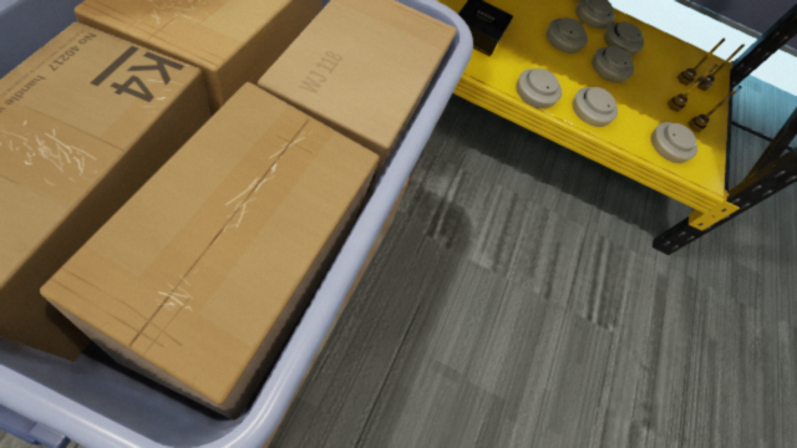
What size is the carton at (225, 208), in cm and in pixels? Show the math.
Physical size ≈ 26.6 cm
Edge pixels: (130, 368), (288, 104)
Apparent size = sqrt((288 - 130)^2 + (368 - 104)^2) = 308 px
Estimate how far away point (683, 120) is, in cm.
107.9
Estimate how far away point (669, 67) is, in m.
1.166
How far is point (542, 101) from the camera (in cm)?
97.7
